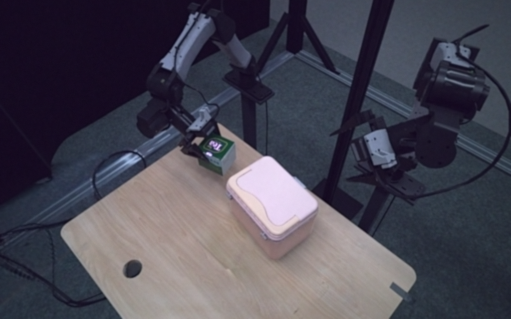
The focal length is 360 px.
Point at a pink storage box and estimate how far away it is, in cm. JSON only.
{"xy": [266, 186], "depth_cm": 91.4}
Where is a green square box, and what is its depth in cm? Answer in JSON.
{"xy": [216, 154], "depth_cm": 95.7}
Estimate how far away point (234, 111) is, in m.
2.145
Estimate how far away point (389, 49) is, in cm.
251.4
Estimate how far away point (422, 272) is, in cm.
153.2
